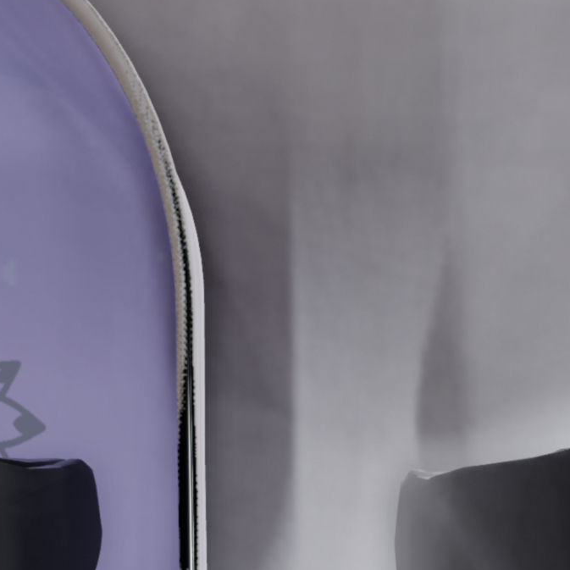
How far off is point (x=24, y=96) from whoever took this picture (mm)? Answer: 123 mm
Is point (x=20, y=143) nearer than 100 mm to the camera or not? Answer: no
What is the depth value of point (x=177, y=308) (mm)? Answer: 79 mm
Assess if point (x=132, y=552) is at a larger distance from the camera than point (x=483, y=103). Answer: yes
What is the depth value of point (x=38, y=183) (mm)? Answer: 128 mm
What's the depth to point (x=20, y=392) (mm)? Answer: 132 mm
